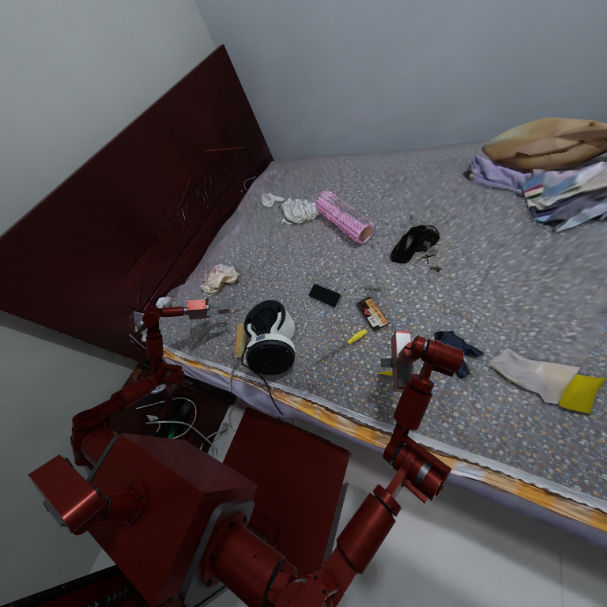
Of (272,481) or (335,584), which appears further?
(272,481)

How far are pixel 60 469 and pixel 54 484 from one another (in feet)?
0.099

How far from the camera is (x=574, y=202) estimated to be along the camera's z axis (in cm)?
94.8

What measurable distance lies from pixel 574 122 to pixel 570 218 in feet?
1.323

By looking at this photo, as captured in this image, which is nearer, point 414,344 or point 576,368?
point 414,344

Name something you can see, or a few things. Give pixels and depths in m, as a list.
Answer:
- tan cushion [522, 142]: 1.075 m
- pink foam roller [334, 213]: 1.297 m
- off-white cloth [558, 380]: 0.725 m
- white crumpled cloth [302, 214]: 1.462 m
- lilac cloth [484, 167]: 1.178 m

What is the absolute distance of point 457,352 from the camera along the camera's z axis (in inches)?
20.73

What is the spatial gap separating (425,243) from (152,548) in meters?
1.294

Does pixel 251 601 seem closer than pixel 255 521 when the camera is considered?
Yes

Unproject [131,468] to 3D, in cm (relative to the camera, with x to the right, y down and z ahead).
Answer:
(-39.1, 37.5, 55.9)

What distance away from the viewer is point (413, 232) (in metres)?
1.159

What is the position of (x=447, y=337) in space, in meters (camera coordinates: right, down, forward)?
(0.527, 0.126, 0.897)

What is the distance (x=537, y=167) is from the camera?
107.1 centimetres

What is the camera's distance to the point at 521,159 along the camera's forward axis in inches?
42.70

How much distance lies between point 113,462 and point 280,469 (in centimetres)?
70.9

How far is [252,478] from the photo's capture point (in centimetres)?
110.4

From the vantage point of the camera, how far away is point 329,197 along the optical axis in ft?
4.399

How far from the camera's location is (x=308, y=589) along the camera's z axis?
380mm
